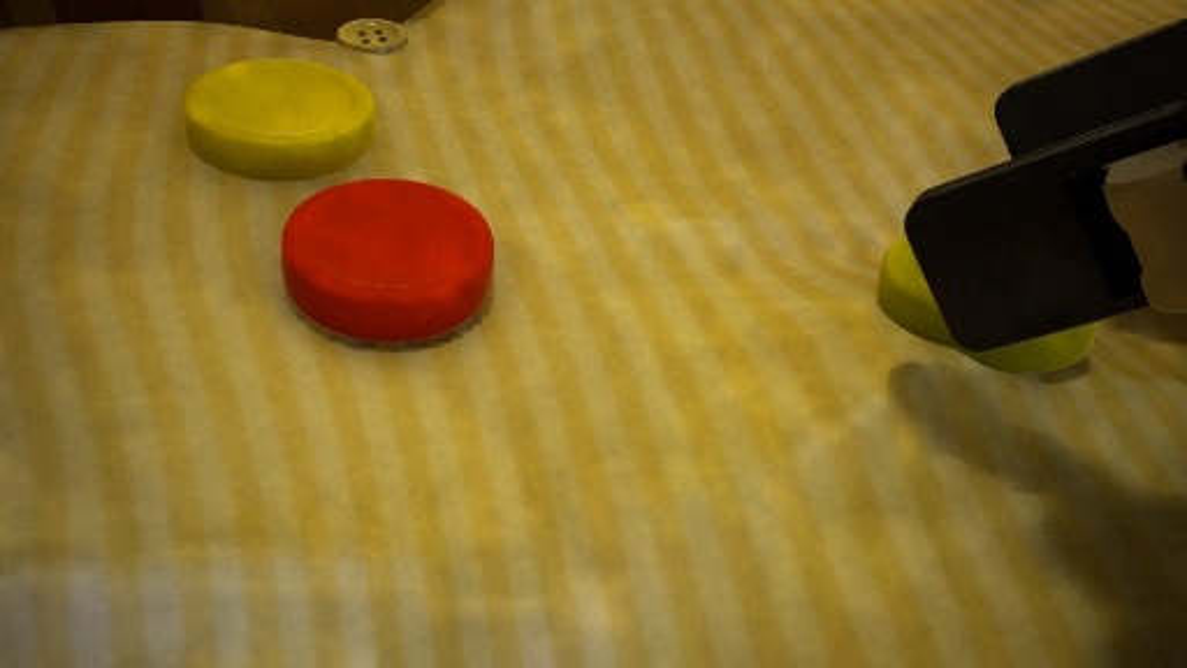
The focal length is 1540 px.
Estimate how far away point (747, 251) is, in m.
0.252
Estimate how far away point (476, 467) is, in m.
0.209
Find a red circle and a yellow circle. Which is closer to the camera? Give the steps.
Red circle: at (379, 242), depth ~ 23.3 cm
Yellow circle: at (288, 121), depth ~ 25.8 cm
Comparison: 23.3 < 25.8
Answer: red circle
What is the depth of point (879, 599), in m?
0.197
